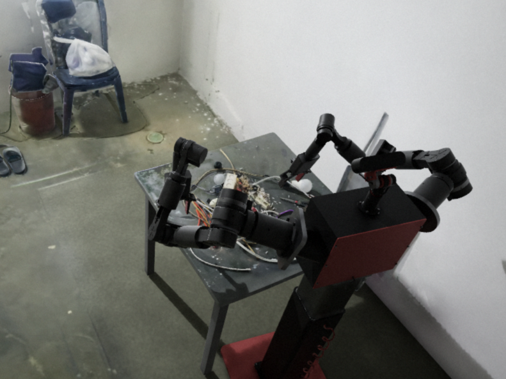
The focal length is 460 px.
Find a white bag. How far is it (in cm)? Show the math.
Pixel: (77, 60)
Edges: (82, 75), (85, 41)
Size in the image = sqrt((85 - 82)^2 + (75 - 41)^2) = 34 px
True size ≈ 23.4 cm
Distance from the camera = focal length * true size / size in the image = 460 * 23.4 / 34 = 316.6 cm
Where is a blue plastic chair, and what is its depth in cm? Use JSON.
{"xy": [110, 78], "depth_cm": 333.3}
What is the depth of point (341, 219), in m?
1.380
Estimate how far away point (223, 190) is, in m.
1.397
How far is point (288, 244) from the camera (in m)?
1.392
